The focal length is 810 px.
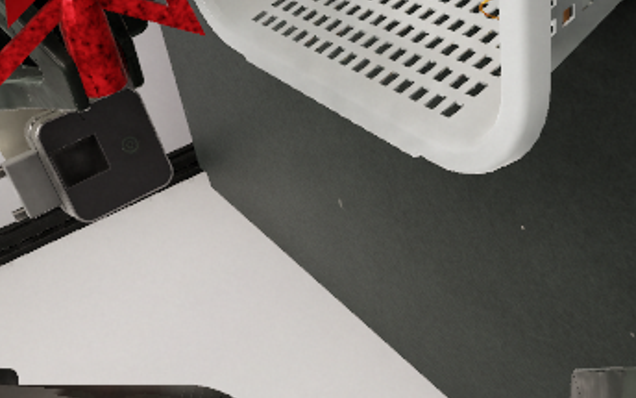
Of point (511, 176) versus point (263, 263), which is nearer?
point (511, 176)

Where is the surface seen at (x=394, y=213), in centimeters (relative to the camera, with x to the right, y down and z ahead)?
(5.8, 1.1, 60.7)

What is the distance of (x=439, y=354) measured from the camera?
650mm

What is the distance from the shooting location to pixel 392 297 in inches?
26.65

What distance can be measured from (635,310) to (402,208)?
207 millimetres

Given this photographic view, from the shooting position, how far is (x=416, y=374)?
70.8 cm

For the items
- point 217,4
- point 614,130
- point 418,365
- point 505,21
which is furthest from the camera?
point 418,365

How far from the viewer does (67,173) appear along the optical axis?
0.305 meters

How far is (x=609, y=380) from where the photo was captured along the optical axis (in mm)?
114

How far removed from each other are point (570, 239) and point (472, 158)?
0.171 meters

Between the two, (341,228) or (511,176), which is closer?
(511,176)

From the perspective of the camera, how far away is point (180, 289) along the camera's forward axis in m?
0.850

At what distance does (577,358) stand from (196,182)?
2.037ft

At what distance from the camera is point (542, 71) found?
257 millimetres

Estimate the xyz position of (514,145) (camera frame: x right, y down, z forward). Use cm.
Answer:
(6.7, -1.8, 27.5)

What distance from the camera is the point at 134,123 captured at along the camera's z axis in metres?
0.303

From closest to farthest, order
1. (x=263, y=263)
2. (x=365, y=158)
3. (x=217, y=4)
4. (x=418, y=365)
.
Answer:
1. (x=217, y=4)
2. (x=365, y=158)
3. (x=418, y=365)
4. (x=263, y=263)

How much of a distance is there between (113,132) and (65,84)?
0.096 m

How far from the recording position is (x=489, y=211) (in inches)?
19.62

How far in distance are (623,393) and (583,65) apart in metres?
0.295

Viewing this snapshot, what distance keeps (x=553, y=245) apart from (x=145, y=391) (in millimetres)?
429

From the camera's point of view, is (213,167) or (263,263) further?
(213,167)

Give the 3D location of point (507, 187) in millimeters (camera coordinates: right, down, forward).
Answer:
(111, -6, 471)
